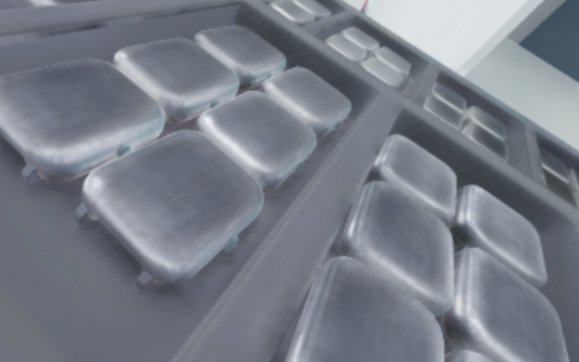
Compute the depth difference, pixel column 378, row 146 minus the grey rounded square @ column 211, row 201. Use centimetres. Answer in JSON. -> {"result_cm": 5.3}
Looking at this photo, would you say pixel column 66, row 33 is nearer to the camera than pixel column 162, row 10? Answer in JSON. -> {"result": true}
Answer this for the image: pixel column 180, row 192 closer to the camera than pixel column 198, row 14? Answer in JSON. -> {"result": true}
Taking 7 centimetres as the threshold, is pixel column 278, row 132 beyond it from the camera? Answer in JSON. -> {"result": true}
